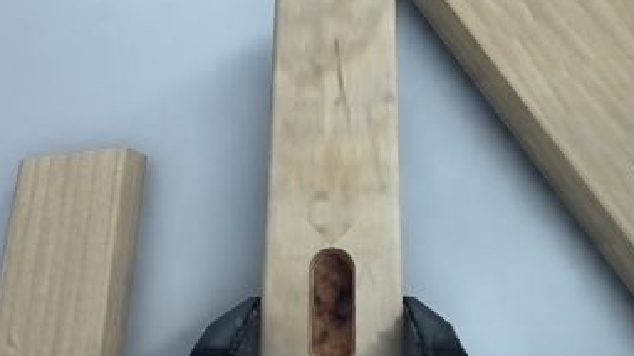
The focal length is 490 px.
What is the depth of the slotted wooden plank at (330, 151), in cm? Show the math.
True span ≈ 3.4 cm
Opposite edges: (268, 151), (398, 151)
Apparent span = 398 - 268 = 130 px
Depth = focal length · true span / apparent span = 490 · 3.4 / 130 = 12.8 cm
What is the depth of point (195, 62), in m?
0.188
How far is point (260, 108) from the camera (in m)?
0.184
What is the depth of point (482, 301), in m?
0.166
